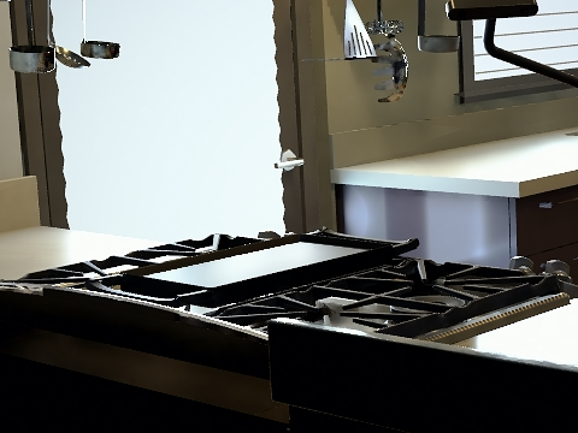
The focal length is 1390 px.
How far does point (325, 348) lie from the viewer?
1606 millimetres

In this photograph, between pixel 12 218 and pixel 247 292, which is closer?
pixel 247 292

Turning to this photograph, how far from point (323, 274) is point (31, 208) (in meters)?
1.182

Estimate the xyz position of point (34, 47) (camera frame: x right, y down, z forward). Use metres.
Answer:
(-0.422, -0.280, 2.307)

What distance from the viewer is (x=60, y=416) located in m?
2.076

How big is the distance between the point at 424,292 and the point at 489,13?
64.5cm

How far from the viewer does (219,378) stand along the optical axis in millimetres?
1945

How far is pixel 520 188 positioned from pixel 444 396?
197.0cm

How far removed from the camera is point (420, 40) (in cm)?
185.1

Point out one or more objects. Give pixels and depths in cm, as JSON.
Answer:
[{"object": "metal utensil", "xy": [58, 51], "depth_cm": 234.5}, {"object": "black griddle plate", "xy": [295, 251], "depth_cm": 228.6}]

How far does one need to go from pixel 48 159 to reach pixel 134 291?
1.179 meters

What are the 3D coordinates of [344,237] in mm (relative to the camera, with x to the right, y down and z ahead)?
(97, 36, 2389)

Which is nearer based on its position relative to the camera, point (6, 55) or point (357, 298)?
point (357, 298)

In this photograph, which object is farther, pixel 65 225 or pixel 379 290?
pixel 65 225

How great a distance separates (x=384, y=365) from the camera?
154.4 centimetres

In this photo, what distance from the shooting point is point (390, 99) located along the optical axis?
1814 millimetres

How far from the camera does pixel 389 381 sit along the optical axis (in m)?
1.543

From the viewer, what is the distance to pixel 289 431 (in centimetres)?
167.9
